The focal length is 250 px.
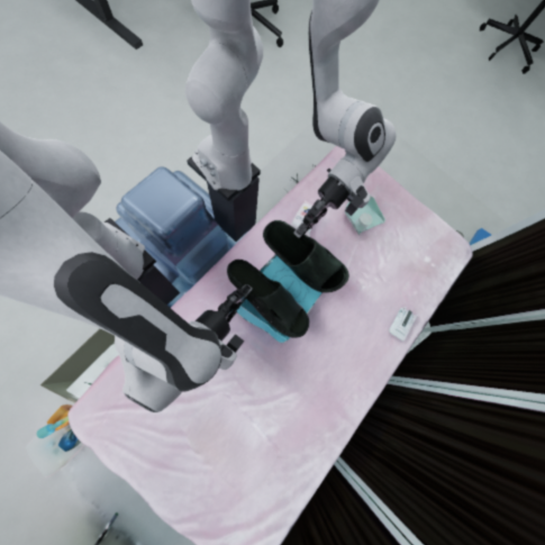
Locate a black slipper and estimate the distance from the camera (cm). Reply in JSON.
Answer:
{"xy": [287, 315], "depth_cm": 63.7}

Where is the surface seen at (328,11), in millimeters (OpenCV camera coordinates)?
(89, -402, 458)

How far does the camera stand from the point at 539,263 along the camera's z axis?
0.940 meters

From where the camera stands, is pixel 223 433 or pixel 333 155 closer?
pixel 223 433

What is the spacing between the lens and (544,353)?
0.737 meters

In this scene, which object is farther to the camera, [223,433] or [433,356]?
[433,356]

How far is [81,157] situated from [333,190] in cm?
53.9

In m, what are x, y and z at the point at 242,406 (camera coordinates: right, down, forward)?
(-0.095, 0.418, 0.725)

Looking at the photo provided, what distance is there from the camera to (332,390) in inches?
30.22

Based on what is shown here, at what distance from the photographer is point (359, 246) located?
963mm

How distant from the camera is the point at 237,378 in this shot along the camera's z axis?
75.4 cm

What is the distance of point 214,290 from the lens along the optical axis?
2.758ft

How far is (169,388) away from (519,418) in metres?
0.885

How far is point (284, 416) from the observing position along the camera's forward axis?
726 mm

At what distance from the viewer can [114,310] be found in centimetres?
26.5

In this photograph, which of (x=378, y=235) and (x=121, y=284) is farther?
(x=378, y=235)

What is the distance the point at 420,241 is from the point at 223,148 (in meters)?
0.792

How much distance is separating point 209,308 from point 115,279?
0.567 metres
